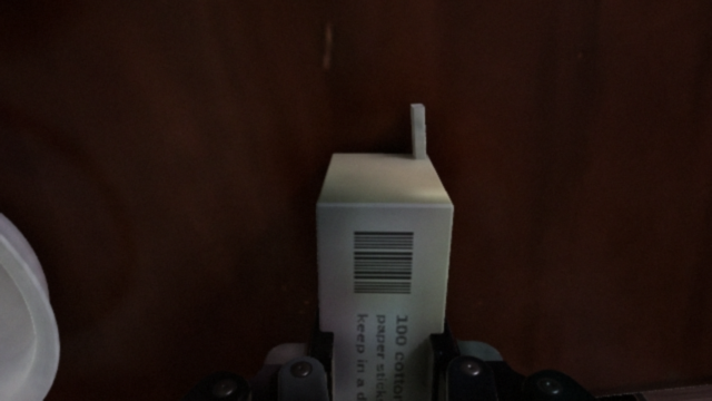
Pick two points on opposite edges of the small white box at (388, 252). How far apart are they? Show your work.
Physical size: about 3.6 cm
Edges: (317, 252), (449, 252)
Size in the image = 449 - 317 = 132 px
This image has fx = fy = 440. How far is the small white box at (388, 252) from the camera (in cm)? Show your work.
Depth = focal length * physical size / size in the image = 440 * 3.6 / 132 = 12.0 cm
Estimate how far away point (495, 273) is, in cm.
19.4
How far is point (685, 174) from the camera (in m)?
0.18
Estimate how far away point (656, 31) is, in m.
0.15
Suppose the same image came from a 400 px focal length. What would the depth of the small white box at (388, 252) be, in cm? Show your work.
Depth = focal length * physical size / size in the image = 400 * 3.6 / 132 = 10.9 cm
